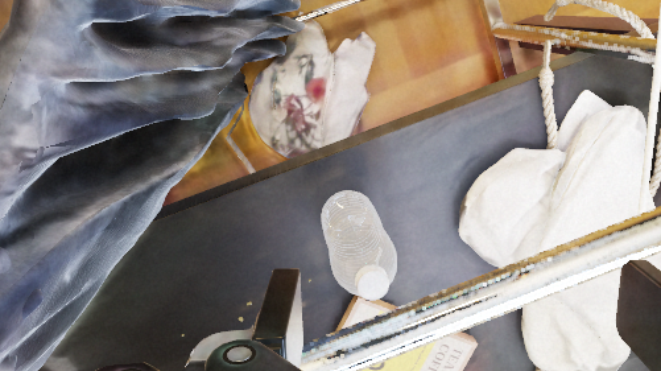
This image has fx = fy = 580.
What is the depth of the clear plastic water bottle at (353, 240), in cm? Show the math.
Physical size ≈ 5.9 cm
Opposite edges: (328, 251), (384, 229)
Apparent size = √((384 - 328)² + (251 - 229)²) = 60 px
Distance = focal length × physical size / apparent size = 580 × 5.9 / 60 = 57.0 cm
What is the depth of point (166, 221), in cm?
65.9
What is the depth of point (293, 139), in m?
1.060
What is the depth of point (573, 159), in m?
0.681
